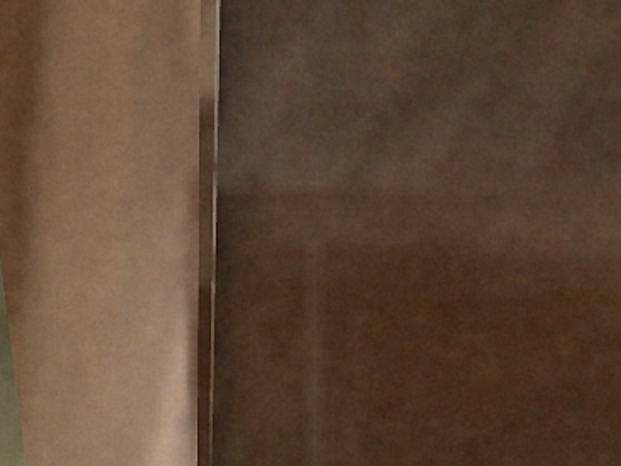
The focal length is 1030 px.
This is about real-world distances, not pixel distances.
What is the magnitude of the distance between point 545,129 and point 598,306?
3.8cm

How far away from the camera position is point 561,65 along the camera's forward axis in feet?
0.568

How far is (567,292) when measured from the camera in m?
0.195

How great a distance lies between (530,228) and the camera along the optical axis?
0.617 feet

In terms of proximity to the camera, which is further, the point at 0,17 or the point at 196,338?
the point at 196,338

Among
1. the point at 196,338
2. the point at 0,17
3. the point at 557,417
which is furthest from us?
the point at 557,417

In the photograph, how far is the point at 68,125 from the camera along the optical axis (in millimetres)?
73

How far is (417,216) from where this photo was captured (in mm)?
186

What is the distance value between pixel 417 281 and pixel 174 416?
6.2 centimetres

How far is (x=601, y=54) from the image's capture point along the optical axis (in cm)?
17.3

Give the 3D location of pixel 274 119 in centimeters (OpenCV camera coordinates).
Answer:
(-0.6, -1.9, 17.5)

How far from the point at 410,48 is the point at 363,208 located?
2.9cm

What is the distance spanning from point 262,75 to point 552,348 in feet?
0.256

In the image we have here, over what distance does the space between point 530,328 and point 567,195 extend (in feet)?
0.092

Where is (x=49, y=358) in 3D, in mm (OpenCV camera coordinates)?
(-18, 9, 71)

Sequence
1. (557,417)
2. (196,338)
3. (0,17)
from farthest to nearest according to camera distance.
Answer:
(557,417) > (196,338) > (0,17)

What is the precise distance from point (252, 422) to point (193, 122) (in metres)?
0.083

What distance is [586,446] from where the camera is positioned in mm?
214

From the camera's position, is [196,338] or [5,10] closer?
[5,10]

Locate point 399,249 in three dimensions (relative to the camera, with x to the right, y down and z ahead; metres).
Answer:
(0.016, 0.003, 0.189)

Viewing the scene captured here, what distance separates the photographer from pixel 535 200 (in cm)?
18.5

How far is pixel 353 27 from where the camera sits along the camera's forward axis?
168mm
